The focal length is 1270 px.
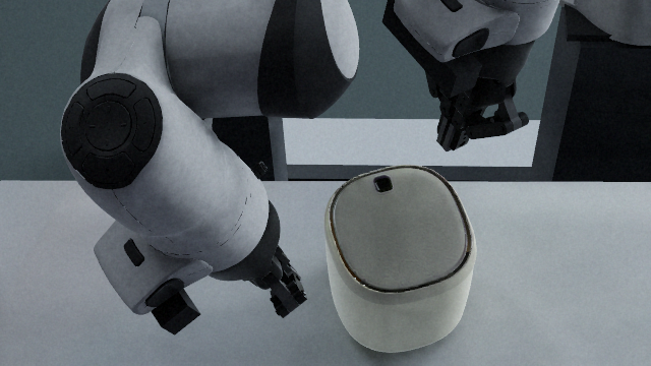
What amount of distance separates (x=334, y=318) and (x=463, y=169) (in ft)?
3.291

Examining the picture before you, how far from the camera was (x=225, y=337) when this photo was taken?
1.232m

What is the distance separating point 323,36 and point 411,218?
36.6cm

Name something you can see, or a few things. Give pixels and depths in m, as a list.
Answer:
- cream trash bin [376,261]: 1.122 m

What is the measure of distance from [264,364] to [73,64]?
1380mm

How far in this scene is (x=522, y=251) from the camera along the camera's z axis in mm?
1276

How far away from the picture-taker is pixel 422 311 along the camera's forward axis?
3.730 feet

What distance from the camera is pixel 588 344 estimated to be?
121.7 centimetres

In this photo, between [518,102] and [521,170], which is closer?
[521,170]

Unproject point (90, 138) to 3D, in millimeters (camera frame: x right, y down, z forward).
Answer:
(-145, -27, 782)

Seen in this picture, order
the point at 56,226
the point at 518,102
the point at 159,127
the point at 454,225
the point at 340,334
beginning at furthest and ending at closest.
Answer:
the point at 518,102
the point at 56,226
the point at 340,334
the point at 454,225
the point at 159,127

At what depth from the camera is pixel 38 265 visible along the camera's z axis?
1283mm

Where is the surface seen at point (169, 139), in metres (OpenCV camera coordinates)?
(-0.095, -0.026, 0.777)

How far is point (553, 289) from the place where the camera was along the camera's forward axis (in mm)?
1251

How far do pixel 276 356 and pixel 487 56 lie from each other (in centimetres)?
38.5

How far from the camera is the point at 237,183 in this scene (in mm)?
873

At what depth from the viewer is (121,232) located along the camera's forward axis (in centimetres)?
92.0

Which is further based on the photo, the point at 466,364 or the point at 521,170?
the point at 521,170
